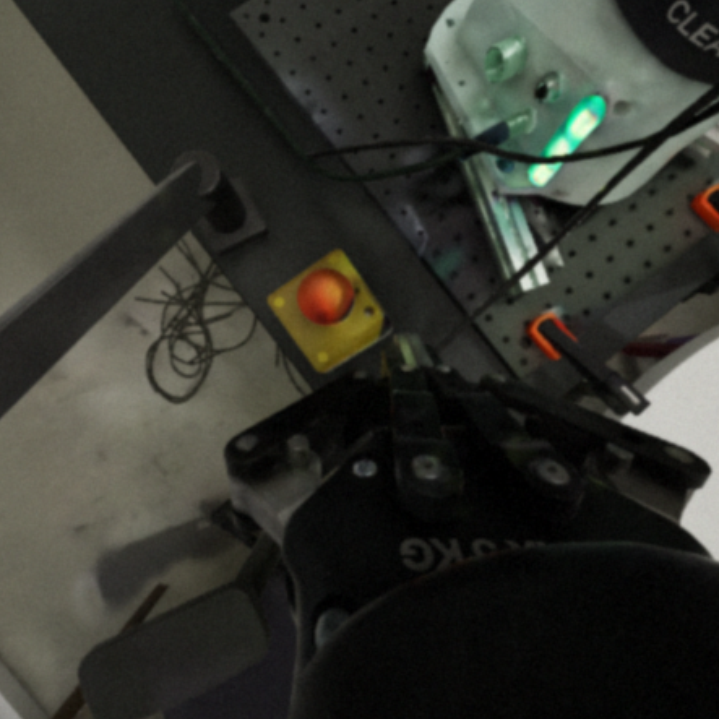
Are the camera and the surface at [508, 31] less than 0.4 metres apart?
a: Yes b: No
a
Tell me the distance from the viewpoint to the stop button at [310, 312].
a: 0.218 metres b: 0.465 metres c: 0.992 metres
a
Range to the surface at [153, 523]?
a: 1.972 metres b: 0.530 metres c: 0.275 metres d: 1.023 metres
d
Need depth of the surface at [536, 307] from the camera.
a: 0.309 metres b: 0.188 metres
a
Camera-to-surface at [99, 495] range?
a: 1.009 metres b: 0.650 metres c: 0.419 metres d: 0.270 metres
a
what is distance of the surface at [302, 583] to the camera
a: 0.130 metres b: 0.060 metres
b
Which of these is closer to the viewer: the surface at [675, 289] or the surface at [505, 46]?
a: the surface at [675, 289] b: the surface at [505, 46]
b
